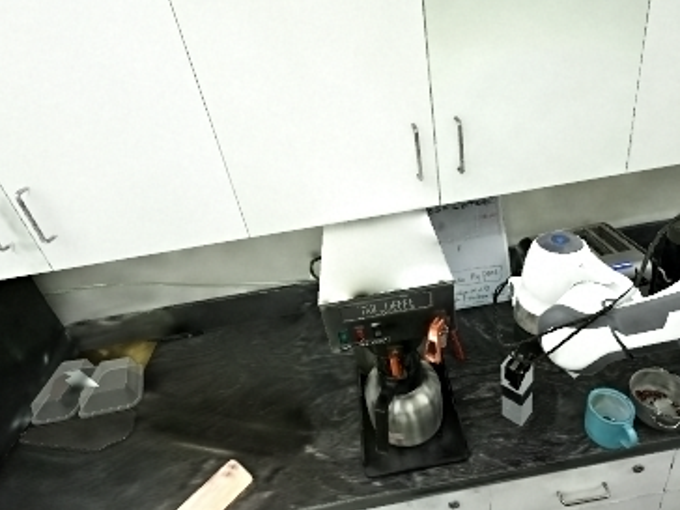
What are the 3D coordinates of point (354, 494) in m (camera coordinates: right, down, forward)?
(0.040, 0.463, 0.871)

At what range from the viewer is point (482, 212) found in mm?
1161

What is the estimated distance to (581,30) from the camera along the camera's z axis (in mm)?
654

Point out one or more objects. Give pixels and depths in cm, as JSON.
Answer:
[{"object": "white drawer", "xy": [649, 481], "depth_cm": 88.4}, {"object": "clear pastry box", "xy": [85, 389], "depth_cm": 122.1}]

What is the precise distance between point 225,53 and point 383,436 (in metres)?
0.751

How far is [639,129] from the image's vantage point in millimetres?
745

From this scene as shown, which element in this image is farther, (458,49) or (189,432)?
(189,432)

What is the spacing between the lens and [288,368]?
119.0 centimetres

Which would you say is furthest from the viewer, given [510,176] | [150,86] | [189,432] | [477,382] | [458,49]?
[189,432]

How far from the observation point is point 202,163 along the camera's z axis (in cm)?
79.8

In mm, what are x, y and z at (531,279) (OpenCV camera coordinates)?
(312, 36, 640)

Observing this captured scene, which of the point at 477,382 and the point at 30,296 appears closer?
the point at 477,382

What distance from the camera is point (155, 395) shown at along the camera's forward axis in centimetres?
122.3

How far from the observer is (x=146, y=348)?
139.5cm

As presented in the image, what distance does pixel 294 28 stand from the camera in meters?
0.670

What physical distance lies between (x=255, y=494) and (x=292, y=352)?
382 millimetres

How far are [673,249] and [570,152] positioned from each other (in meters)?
0.603

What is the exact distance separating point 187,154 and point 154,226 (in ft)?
0.570
